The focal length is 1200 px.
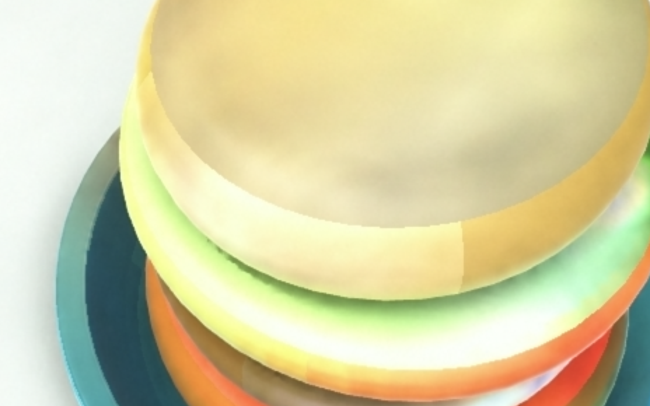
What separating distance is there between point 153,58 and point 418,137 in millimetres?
33

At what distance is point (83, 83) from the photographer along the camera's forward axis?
0.222 metres

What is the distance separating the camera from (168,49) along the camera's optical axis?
136 mm

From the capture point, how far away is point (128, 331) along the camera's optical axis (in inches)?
7.10

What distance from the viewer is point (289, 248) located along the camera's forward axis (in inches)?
4.94

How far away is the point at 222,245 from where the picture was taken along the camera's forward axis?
0.436ft

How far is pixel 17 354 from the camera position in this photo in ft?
0.613

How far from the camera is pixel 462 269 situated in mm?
126

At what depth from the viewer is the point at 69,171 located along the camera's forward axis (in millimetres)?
209

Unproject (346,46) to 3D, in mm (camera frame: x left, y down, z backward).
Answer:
(-2, -18, -135)

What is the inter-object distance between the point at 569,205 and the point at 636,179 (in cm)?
2.3

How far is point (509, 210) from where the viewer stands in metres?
0.124

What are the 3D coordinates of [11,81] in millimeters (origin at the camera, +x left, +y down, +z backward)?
(58, -23, -222)

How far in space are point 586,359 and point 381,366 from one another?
0.135 ft

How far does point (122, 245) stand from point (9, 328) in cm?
2.3

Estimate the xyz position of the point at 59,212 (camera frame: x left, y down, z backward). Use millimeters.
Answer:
(45, 2, -204)
